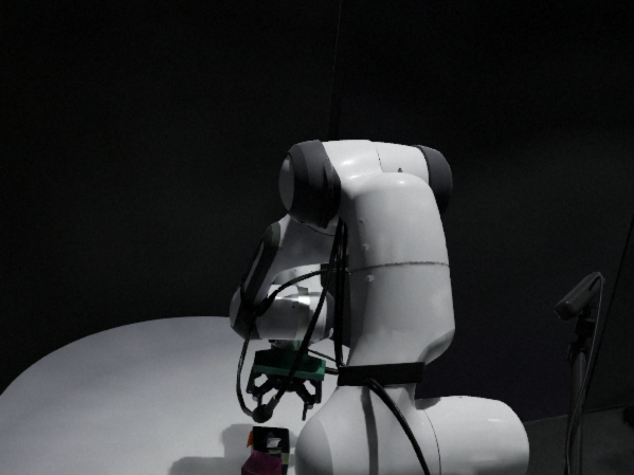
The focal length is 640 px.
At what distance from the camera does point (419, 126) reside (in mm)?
2181

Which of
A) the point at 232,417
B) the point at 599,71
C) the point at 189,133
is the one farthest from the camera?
the point at 599,71

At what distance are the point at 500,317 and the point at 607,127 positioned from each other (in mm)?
874

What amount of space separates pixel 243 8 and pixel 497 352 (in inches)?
68.86

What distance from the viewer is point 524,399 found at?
2.89 m

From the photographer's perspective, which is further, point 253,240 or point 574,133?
point 574,133

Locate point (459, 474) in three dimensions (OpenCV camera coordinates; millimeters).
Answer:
(140, 233, 622)

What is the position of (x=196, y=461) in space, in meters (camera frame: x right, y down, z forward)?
(-0.250, 0.466, 1.321)

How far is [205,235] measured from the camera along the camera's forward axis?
202.7 cm

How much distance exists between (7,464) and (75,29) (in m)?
1.09

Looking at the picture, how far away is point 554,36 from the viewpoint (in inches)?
89.76

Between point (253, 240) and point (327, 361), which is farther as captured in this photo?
point (253, 240)

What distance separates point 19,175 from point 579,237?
7.019 ft

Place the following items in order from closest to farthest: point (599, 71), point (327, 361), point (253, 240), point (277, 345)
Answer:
1. point (277, 345)
2. point (327, 361)
3. point (253, 240)
4. point (599, 71)

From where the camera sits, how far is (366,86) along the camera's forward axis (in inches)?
80.74

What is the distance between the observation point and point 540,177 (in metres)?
2.48

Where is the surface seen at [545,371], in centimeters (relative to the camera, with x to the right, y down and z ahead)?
(104.0, 61.1, 288.3)

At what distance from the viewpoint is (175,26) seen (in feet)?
5.86

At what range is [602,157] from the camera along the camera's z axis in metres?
2.58

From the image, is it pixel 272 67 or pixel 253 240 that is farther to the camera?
pixel 253 240

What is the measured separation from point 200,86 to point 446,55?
0.83 metres

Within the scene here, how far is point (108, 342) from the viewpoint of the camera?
5.750 feet

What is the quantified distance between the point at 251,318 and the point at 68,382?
72.4cm
